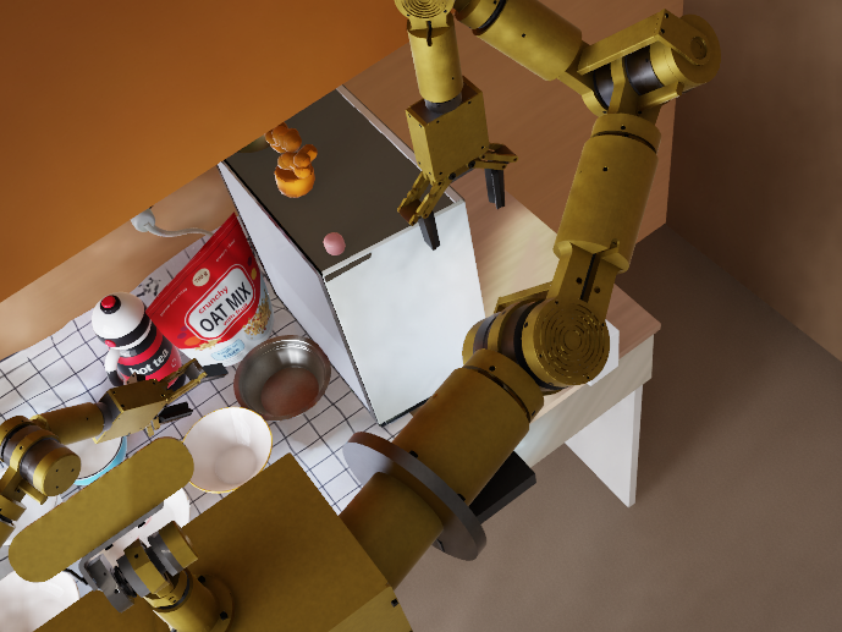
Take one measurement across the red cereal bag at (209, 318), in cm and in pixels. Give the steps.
Physical span ~ 19.6 cm
Opposite edges: (181, 350), (258, 266)
Span in the image = sqrt((258 - 181)**2 + (350 - 266)**2) = 114 px
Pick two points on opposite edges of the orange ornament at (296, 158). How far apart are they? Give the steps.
Physical span ~ 5.6 cm
Opposite edges: (277, 163), (317, 153)
Span in the image = sqrt((317 - 277)**2 + (163 - 153)**2) = 41 px
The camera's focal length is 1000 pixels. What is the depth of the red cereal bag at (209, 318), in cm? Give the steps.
Distance = focal length * physical span / span in the image = 1000 * 19.6 / 114 = 171.9 cm
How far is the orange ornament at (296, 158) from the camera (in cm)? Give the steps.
Distance = focal length * physical span / span in the image = 1000 * 5.6 / 41 = 136.6 cm
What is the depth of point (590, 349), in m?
1.028
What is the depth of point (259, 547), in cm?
91.0
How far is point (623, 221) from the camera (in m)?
1.028
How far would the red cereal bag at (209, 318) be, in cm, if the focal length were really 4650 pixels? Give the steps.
Distance = focal length * physical span / span in the image = 4650 * 19.6 / 114 = 799.5 cm
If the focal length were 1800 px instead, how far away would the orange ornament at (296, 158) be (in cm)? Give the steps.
Distance = focal length * physical span / span in the image = 1800 * 5.6 / 41 = 245.9 cm
